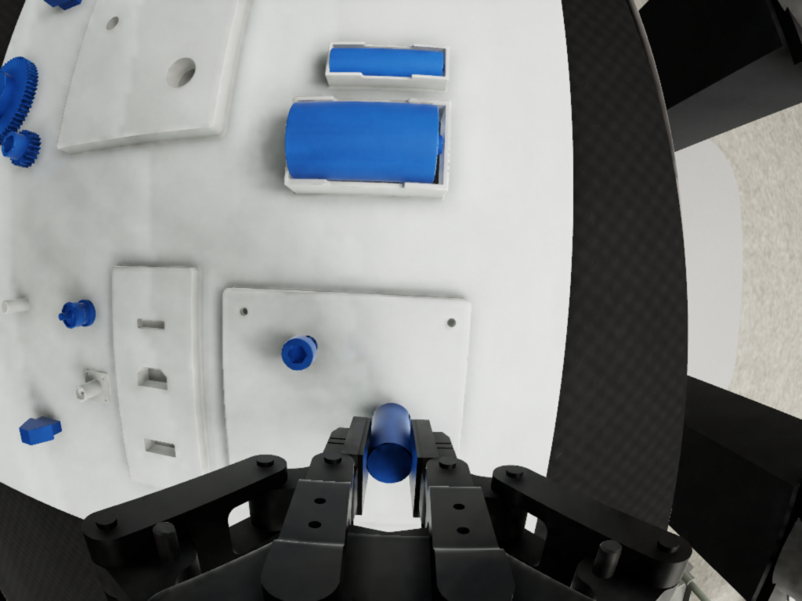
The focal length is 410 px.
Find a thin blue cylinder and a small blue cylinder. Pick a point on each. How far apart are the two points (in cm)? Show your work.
Thin blue cylinder: pixel (424, 63), depth ≈ 15.8 cm
Small blue cylinder: pixel (300, 347), depth ≈ 15.8 cm
Gap in the image plane ≈ 13.1 cm
Depth gap = 15.8 − 15.8 = 0.0 cm
Distance = √(gap in the image plane² + depth gap²) = √(13.1² + 0.0²) = 13.1 cm
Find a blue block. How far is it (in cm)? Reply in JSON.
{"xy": [32, 433], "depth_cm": 15.9}
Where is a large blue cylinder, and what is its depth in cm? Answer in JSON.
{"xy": [410, 150], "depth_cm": 14.4}
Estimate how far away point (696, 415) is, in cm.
39.5
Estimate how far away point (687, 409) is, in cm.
41.8
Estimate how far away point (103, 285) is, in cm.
17.7
